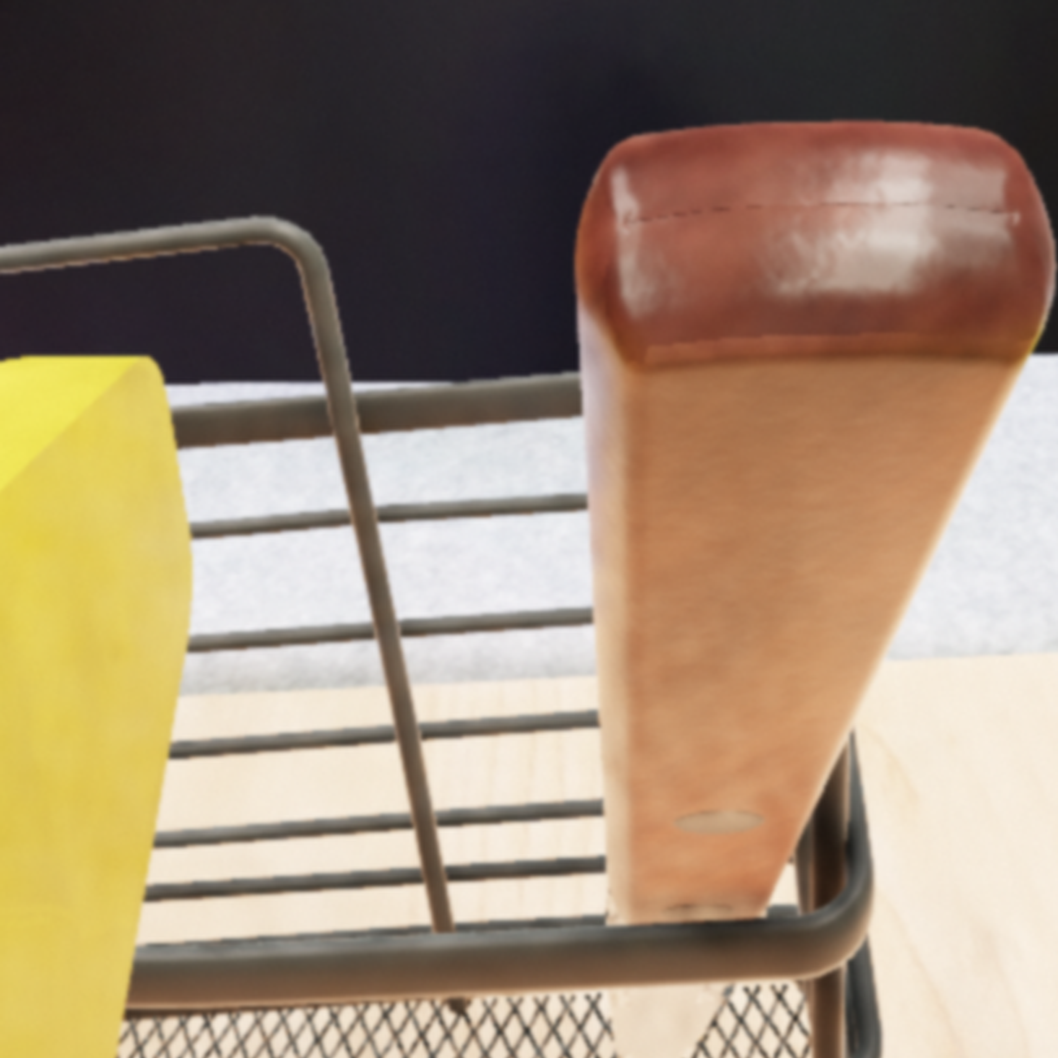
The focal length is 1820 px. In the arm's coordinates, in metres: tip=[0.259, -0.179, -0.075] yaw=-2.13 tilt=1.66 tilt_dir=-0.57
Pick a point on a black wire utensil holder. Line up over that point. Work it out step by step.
Black wire utensil holder: pixel (240, 976)
Where the gripper would land: (698, 652)
Gap right in the image ≈ -0.035 m
Gap up in the image ≈ 0.026 m (measured in the arm's xy plane; from this camera angle, the point appears below the landing spot)
Image right, in the arm's axes = (cos(yaw), sin(yaw)) = (cos(-2.13), sin(-2.13)) = (-0.531, -0.848)
Image up, in the arm's axes = (-sin(yaw), cos(yaw)) = (0.848, -0.531)
Move = gap right · image right + gap up · image up = -0.035 · (-0.531, -0.848) + 0.026 · (0.848, -0.531) = (0.041, 0.016) m
Goal = tip + move = (0.259, -0.179) + (0.041, 0.016) = (0.300, -0.163) m
Distance to move = √(0.041² + 0.016²) = 0.044 m
Lined up before the move (within 0.02 m)? 0.044 ≥ 0.02, so no
